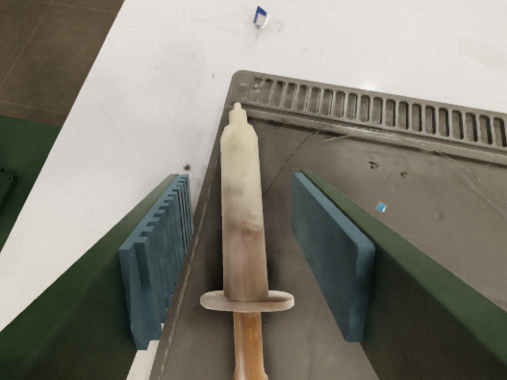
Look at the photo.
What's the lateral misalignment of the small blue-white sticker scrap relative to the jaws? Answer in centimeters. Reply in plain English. It's 1.4 centimetres to the right.
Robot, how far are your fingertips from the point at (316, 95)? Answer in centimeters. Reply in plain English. Distance is 7.9 centimetres.
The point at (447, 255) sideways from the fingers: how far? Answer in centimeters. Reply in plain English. Roughly 9.1 centimetres to the right.
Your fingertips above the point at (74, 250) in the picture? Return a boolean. True.
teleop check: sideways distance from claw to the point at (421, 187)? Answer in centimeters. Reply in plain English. Roughly 8.7 centimetres to the right.
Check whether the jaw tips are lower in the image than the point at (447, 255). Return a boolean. False.
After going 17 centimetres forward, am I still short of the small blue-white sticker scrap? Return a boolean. False
